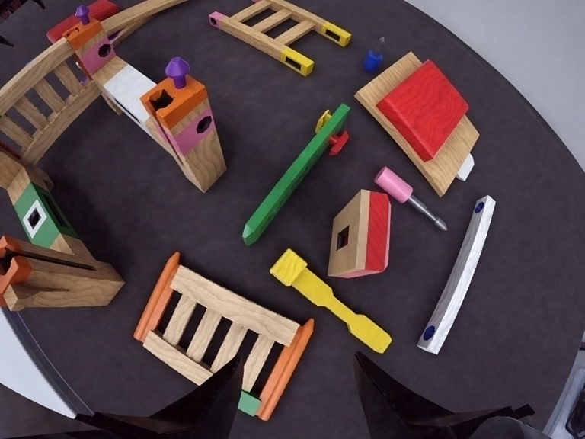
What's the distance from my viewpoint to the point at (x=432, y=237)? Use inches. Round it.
Approx. 10 inches
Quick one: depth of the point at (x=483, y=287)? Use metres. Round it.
Approx. 0.24 metres
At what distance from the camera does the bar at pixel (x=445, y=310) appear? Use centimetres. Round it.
Approx. 21 centimetres
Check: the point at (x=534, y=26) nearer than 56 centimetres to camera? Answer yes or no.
Yes
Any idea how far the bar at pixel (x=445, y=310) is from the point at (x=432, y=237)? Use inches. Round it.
Approx. 3 inches
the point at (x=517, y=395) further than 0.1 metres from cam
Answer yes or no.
Yes
